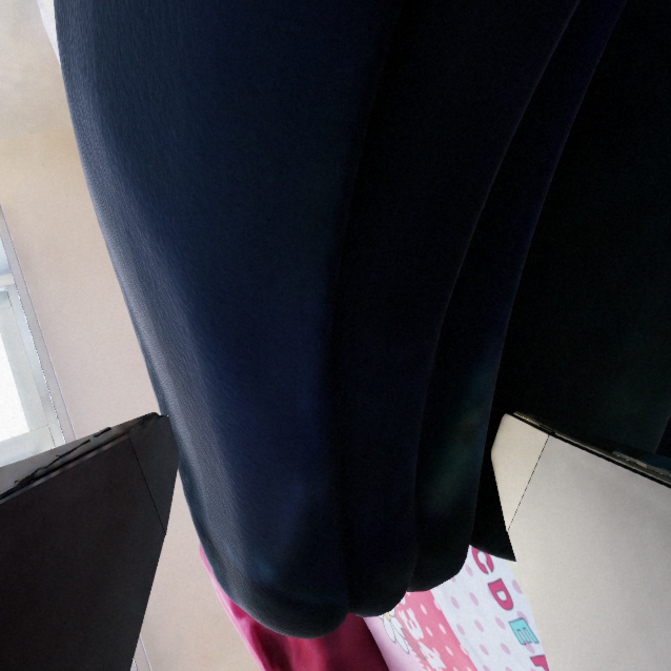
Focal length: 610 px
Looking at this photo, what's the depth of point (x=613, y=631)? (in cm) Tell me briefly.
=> Somewhere near 6.4 centimetres.
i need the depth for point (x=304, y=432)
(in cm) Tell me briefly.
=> About 11.3 centimetres.
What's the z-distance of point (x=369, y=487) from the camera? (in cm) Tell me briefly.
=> Maybe 13.2 centimetres.
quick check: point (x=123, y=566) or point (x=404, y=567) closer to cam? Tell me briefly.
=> That's point (x=123, y=566).
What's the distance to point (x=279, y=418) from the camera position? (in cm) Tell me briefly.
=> 11.0 centimetres, roughly.
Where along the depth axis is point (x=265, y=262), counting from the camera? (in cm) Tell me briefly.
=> Approximately 8.8 centimetres.
